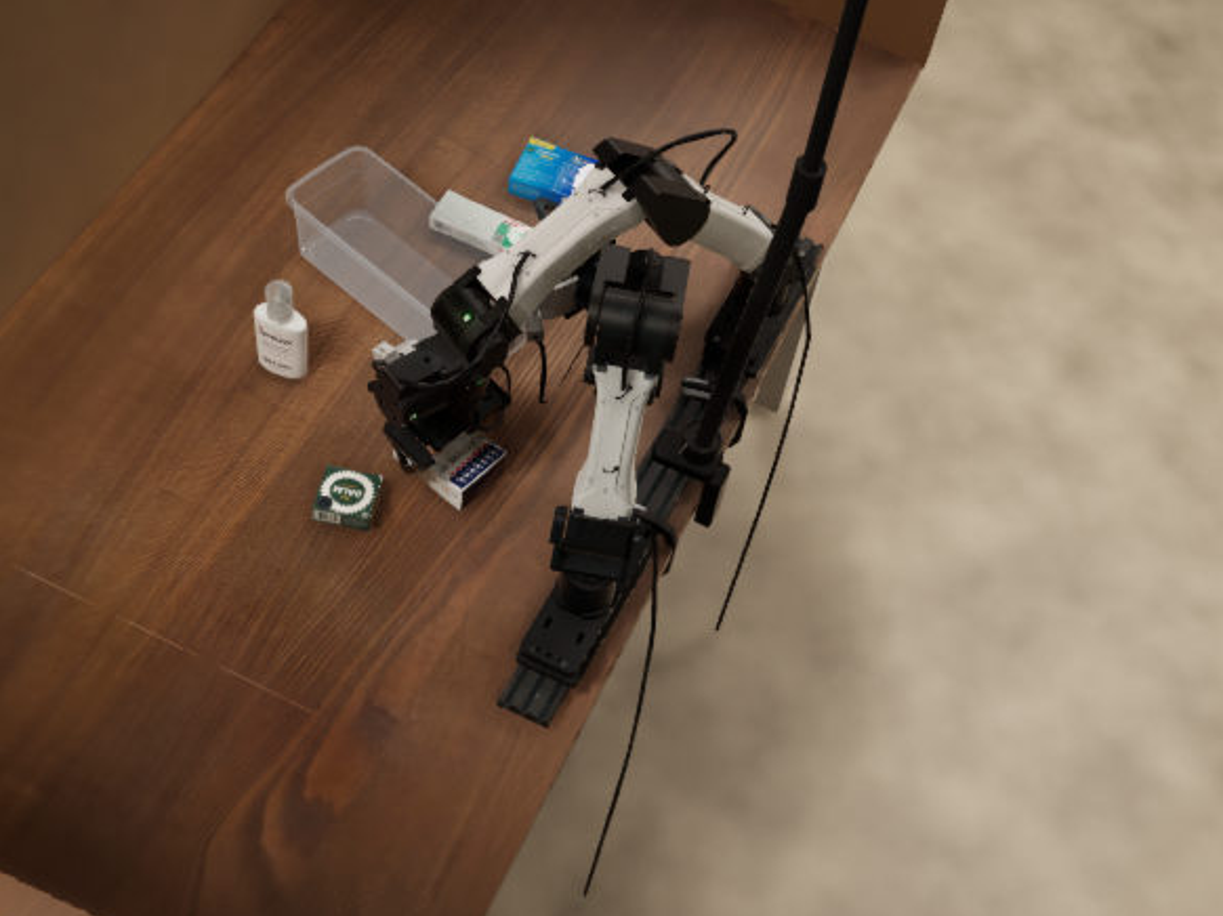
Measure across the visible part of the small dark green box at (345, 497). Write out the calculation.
True size ≈ 6.9 cm
Edges: (317, 491), (377, 504)
Size in the image = √((377 - 317)² + (504 - 491)²) = 61 px
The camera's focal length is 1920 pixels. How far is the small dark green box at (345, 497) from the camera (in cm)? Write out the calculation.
Distance from the camera = focal length · true size / size in the image = 1920 · 6.9 / 61 = 217.2 cm
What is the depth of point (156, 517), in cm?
213.7
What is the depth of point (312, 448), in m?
2.221
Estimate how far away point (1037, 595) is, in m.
3.204
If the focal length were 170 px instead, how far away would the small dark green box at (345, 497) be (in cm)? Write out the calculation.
Distance from the camera = focal length · true size / size in the image = 170 · 6.9 / 61 = 19.2 cm
